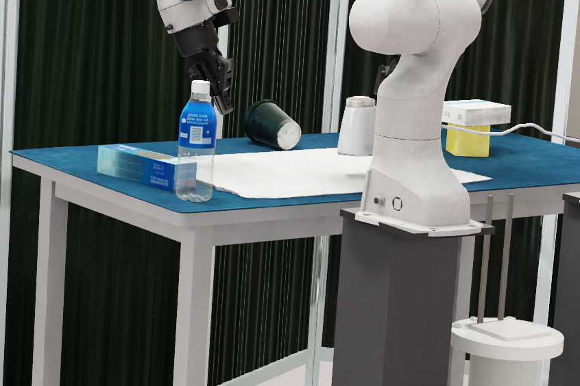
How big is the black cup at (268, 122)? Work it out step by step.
Real size ≈ 10.7 cm
Edge pixels: (250, 116), (300, 133)
Size in pixels = √((300 − 250)² + (133 − 116)²) = 53 px
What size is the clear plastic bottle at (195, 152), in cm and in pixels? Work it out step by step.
Real size ≈ 18.5 cm
Edge pixels: (191, 201), (200, 93)
Size in pixels = √((200 − 191)² + (201 − 93)²) = 108 px
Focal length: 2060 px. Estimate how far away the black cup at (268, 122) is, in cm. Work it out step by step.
Distance = focal length × real size / size in pixels = 2060 × 10.7 / 53 = 415.9 cm
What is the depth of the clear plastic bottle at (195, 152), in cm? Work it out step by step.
Distance = focal length × real size / size in pixels = 2060 × 18.5 / 108 = 352.9 cm
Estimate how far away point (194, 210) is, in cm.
344.2
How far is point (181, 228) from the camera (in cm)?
353.8
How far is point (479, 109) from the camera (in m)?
4.121
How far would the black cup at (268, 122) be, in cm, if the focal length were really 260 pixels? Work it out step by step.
Distance = focal length × real size / size in pixels = 260 × 10.7 / 53 = 52.5 cm
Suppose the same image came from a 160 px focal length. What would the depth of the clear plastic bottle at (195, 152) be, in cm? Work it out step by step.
Distance = focal length × real size / size in pixels = 160 × 18.5 / 108 = 27.4 cm
